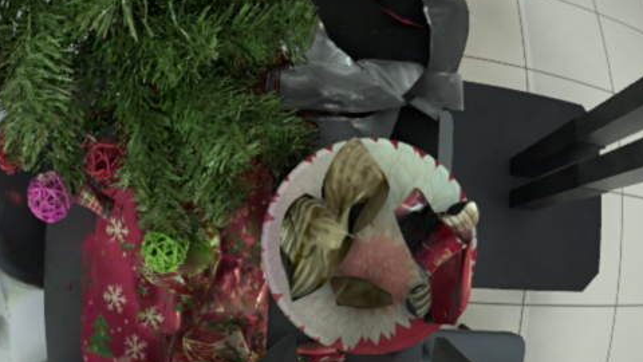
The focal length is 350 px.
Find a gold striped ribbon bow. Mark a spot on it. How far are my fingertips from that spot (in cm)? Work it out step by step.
Where the fingertips would meet: pixel (365, 352), depth ~ 10.5 cm
Gold striped ribbon bow: pixel (308, 221), depth ~ 22.2 cm
Forward = object depth - fingertip depth = 22.2 - 10.5 = 11.7 cm
Right of the fingertips ~ -3.4 cm
Down from the fingertips ~ -4.3 cm
Total distance = sqrt(forward**2 + right**2 + down**2) = sqrt(11.7**2 + (-3.4)**2 + (-4.3)**2) = 12.9 cm
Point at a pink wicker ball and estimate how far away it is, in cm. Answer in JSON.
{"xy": [59, 196], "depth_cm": 22.2}
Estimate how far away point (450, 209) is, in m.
0.239
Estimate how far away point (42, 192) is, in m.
0.211
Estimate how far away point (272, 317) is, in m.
0.416
